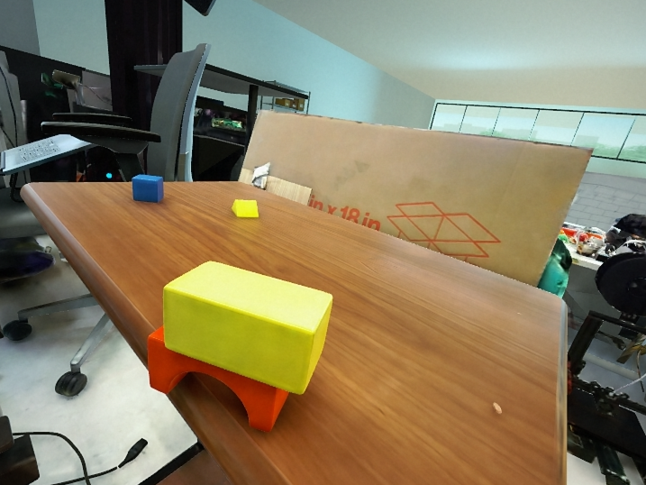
1. Could you check if the yellow triangular block at pixel (x=242, y=205) is closer to the camera than 0.19 metres? True or false?
False.
2. Can you tell how far the yellow rectangular block at pixel (x=270, y=338) is from the camera?
0.102 metres.
3. Could you check if the grey chair at pixel (x=181, y=96) is closer to the camera than 0.4 metres? True or false?
False.
